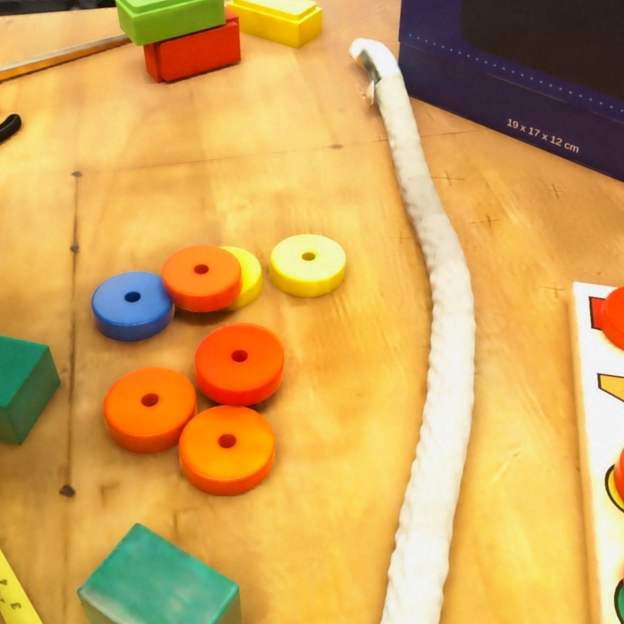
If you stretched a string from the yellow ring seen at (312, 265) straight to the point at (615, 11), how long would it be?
199 millimeters
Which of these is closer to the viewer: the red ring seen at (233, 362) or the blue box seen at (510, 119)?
the red ring
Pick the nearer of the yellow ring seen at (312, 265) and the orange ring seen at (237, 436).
the orange ring
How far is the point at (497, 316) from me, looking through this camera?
356 millimeters
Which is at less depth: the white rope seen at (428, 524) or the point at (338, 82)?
the white rope seen at (428, 524)
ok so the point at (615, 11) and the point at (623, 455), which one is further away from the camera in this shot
the point at (615, 11)
